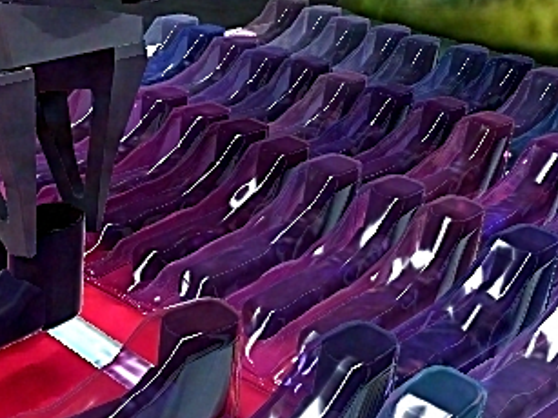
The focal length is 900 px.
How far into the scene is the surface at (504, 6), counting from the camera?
980 millimetres
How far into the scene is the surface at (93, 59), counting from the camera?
341 millimetres
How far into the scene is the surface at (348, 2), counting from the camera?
1103 millimetres
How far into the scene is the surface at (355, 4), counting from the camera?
1092 millimetres
